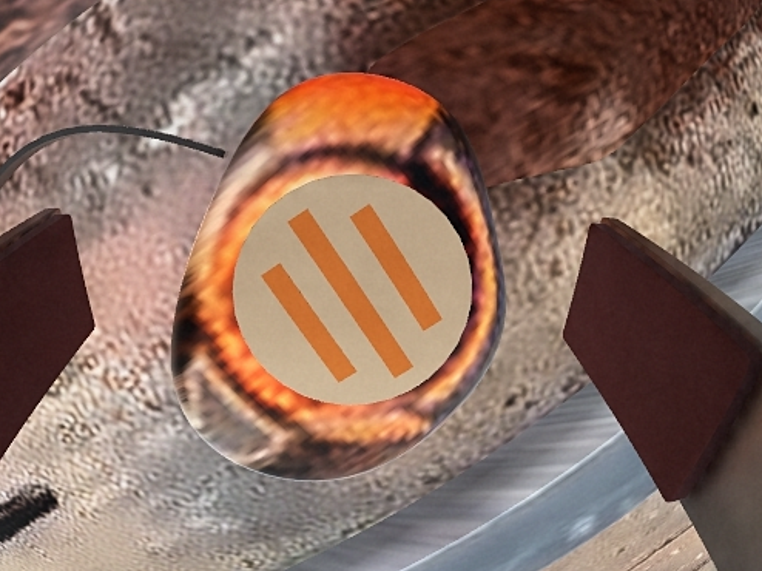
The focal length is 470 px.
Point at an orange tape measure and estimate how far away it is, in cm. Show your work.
Location: (332, 338)
Edges: (197, 233), (501, 334)
Size in pixels = √((501 - 197)² + (334 - 233)²) = 320 px
Real size ≈ 5.9 cm
Distance from the camera = focal length × real size / size in pixels = 470 × 5.9 / 320 = 8.7 cm
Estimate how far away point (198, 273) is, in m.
0.082
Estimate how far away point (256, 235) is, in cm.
7.7
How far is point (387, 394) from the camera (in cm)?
8.5
